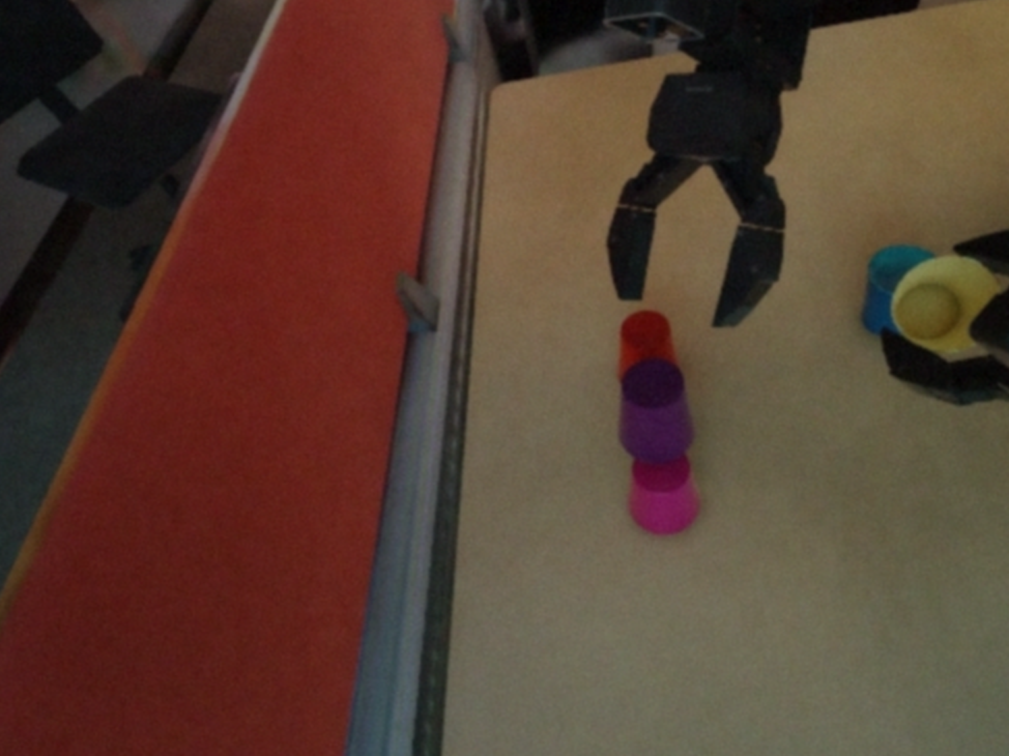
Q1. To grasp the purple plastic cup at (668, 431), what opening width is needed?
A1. about 2.6 in

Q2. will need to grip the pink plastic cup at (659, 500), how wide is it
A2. about 2.9 in

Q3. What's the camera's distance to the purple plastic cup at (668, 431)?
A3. about 20.8 in

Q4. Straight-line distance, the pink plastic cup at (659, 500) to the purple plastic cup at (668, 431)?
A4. about 2.8 in

